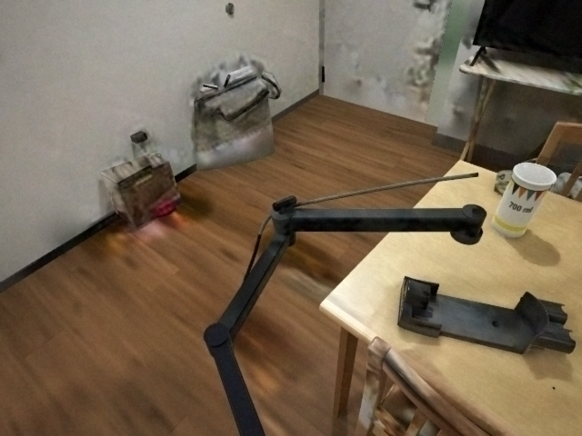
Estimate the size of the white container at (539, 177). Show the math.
Real size ≈ 19.4 cm
Edge pixels: (504, 236), (539, 164)
Size in pixels = sqrt((539 - 504)^2 + (236 - 164)^2) = 80 px
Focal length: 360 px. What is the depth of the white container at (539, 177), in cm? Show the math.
Distance = focal length * real size / size in pixels = 360 * 19.4 / 80 = 87.3 cm
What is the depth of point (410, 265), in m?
0.872
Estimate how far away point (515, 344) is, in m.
0.703
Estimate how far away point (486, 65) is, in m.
1.826
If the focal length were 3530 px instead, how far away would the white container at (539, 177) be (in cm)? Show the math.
Distance = focal length * real size / size in pixels = 3530 * 19.4 / 80 = 856.0 cm
